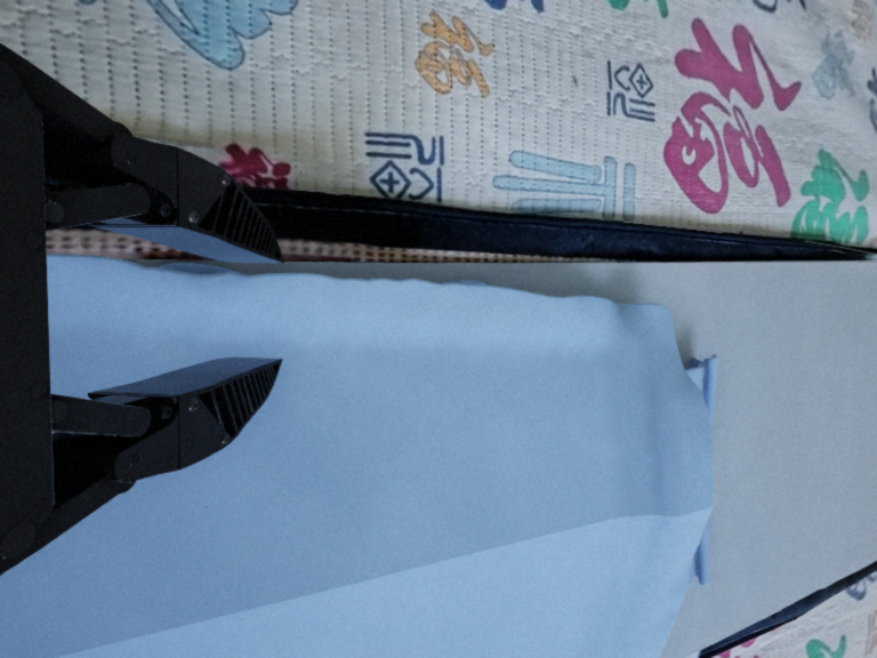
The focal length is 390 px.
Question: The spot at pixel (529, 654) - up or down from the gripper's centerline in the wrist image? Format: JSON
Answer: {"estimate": "down"}

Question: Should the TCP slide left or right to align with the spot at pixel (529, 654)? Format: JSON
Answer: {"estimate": "right"}

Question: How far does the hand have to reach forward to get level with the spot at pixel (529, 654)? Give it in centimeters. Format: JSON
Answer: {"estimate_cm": 12.4}

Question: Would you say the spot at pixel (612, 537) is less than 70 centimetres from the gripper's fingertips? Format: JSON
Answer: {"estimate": true}

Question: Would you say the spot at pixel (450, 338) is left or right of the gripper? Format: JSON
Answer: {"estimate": "right"}

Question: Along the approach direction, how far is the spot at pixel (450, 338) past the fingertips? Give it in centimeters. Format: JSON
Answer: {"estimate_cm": 8.6}

